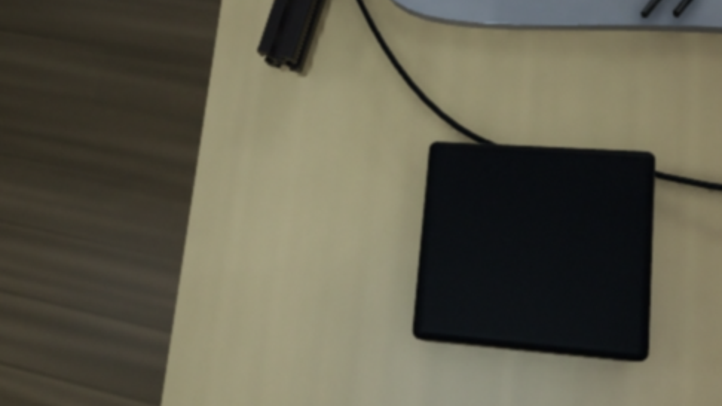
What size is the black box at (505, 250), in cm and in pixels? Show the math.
Physical size: about 12.4 cm
Opposite edges: (420, 246), (651, 257)
Apparent size = sqrt((651 - 420)^2 + (257 - 246)^2) = 231 px
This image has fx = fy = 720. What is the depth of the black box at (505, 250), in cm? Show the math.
Distance = focal length * physical size / apparent size = 720 * 12.4 / 231 = 38.6 cm
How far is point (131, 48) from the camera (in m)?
1.380
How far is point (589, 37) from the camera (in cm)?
46.4
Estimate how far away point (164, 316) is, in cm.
127.1
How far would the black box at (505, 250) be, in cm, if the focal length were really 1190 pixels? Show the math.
Distance = focal length * physical size / apparent size = 1190 * 12.4 / 231 = 63.9 cm
